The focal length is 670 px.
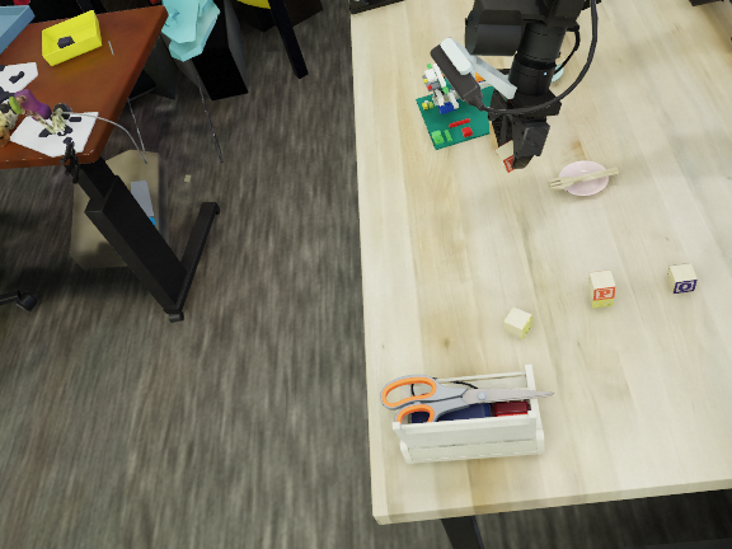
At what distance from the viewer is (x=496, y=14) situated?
0.843m

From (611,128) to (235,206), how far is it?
64.64 inches

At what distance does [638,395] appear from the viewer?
898 millimetres

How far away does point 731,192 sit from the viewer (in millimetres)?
1059

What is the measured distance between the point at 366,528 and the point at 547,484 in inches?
38.31

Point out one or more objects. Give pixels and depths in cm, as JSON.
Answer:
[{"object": "orange scissors", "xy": [442, 398], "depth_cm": 88.8}, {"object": "yellow tray", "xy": [76, 41], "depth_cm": 201.8}, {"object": "wooden fork", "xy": [561, 184], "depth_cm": 112.6}, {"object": "white box", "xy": [503, 428], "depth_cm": 78.8}]

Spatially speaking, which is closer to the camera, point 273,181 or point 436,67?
point 436,67

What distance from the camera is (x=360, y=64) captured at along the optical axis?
1.475 meters

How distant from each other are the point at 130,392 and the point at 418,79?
4.535ft

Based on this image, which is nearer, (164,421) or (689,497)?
(689,497)

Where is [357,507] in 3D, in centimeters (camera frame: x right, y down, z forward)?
(-2.2, 61.1, 175.6)

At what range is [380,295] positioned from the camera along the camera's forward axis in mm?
1088

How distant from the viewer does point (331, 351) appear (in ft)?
6.768

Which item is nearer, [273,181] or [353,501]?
[353,501]

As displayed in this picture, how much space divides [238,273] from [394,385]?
1.520 m

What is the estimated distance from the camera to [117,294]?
2407 mm

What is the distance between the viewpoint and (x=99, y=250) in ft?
7.980

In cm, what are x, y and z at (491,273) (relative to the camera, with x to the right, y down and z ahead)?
(19.8, -0.1, 106.6)
